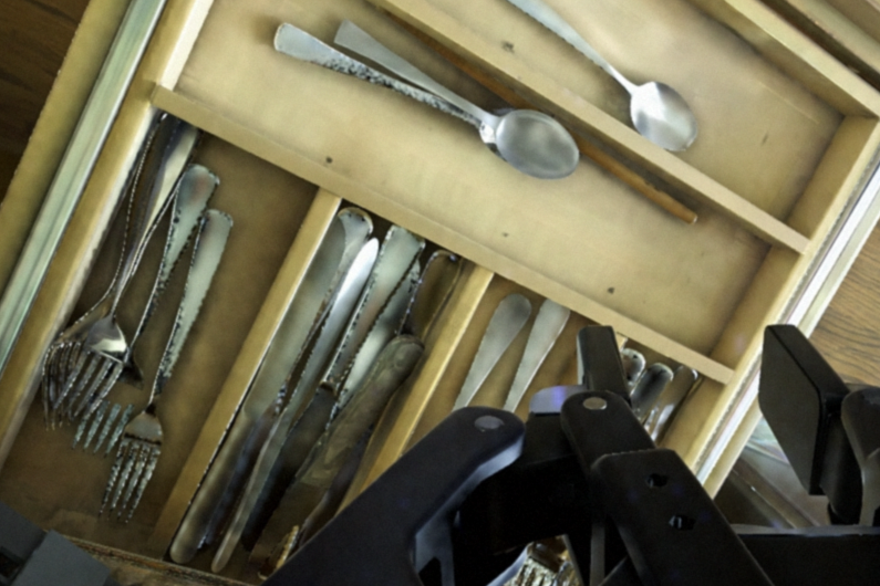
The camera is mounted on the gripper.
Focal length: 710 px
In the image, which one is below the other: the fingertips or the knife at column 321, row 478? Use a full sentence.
The knife at column 321, row 478 appears below the fingertips in the image.
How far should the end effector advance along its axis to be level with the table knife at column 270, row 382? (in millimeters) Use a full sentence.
The approach depth from the fingertips to the table knife at column 270, row 382 is about 213 mm.
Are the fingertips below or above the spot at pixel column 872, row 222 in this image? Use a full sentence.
The fingertips appear below the spot at pixel column 872, row 222 in the image.
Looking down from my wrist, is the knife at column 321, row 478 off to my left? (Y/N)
Y
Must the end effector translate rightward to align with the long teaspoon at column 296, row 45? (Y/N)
N
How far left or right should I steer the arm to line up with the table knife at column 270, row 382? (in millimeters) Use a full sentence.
The lateral offset of the table knife at column 270, row 382 from the gripper fingertips is 190 mm to the left.
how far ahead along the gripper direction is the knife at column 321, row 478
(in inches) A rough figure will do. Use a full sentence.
For the fingertips to be even with the knife at column 321, row 478, the arm must advance 8 in.
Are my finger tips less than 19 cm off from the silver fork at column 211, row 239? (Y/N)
N
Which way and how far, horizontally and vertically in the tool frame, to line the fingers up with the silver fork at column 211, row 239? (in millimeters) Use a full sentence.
The gripper should go 213 mm to the left and 31 mm down.
